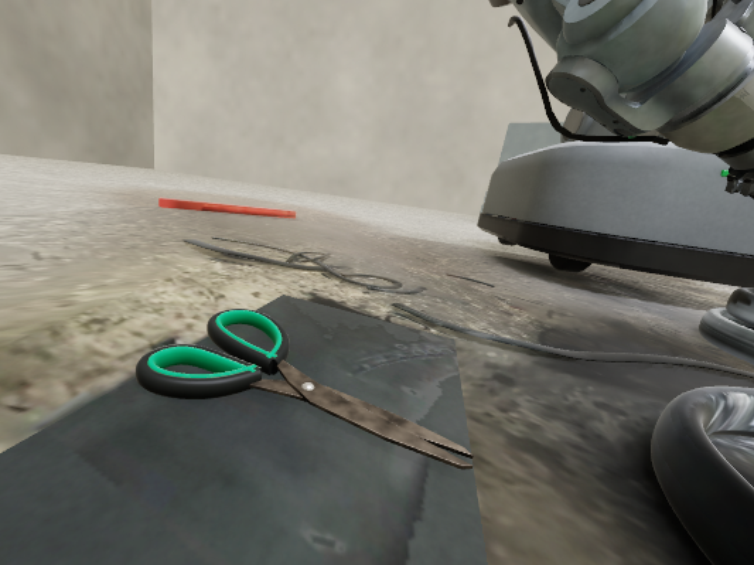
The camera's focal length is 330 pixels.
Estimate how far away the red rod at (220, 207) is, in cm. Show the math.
Physical size ≈ 38.9 cm
Edges: (158, 202), (295, 215)
Size in the image = √((295 − 158)² + (215 − 202)²) = 138 px
Depth = focal length × physical size / size in the image = 330 × 38.9 / 138 = 93.0 cm
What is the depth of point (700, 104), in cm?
27.1
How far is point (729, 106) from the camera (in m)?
0.26
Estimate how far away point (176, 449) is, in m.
0.14
